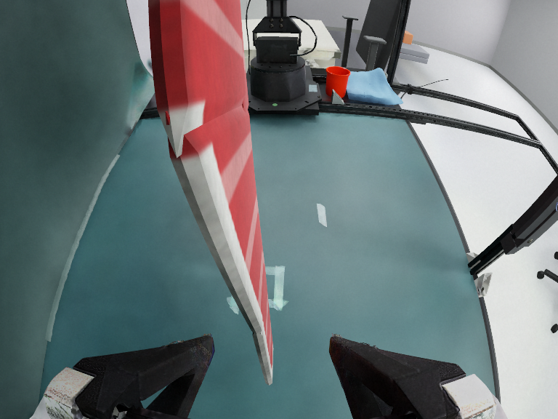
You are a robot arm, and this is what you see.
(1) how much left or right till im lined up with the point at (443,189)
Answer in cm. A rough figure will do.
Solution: Right: 32 cm
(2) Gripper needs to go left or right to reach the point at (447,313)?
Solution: Right
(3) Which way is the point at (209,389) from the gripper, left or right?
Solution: Left
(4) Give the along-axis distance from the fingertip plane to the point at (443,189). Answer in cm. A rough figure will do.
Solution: 30 cm
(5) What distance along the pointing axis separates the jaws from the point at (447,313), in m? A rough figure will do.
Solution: 0.14 m
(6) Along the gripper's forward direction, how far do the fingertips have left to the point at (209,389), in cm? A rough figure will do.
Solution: 9 cm
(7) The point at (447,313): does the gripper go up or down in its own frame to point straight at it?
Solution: Down
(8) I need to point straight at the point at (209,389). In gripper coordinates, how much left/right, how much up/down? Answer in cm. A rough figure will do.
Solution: Left: 8 cm and down: 14 cm
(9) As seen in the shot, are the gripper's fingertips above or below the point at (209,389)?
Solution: Above
